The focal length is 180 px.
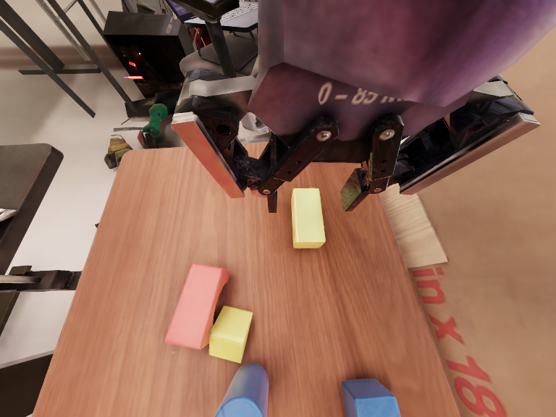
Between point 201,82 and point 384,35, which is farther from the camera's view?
point 201,82

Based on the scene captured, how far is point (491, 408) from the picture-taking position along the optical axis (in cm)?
14.2

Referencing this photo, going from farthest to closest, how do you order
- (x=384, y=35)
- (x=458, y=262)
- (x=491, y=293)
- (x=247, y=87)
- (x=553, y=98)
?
(x=458, y=262) > (x=491, y=293) > (x=553, y=98) > (x=247, y=87) > (x=384, y=35)

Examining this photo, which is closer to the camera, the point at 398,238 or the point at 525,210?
the point at 525,210

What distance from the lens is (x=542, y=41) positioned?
0.406 feet

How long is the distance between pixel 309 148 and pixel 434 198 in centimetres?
18.4

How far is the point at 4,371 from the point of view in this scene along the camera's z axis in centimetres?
24.2

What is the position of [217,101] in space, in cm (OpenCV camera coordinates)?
(-2.4, -4.2, 7.1)

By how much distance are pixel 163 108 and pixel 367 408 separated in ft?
5.536

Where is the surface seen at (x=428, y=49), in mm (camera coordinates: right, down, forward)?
(26, -28, 31)

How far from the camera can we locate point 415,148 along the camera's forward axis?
115 mm

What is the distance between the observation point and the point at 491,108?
2.81 inches

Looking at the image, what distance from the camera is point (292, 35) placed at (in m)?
0.038

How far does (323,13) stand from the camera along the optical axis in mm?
34

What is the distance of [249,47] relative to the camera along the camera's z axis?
77.2 cm

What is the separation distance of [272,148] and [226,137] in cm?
3.5

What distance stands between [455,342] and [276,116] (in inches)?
9.66
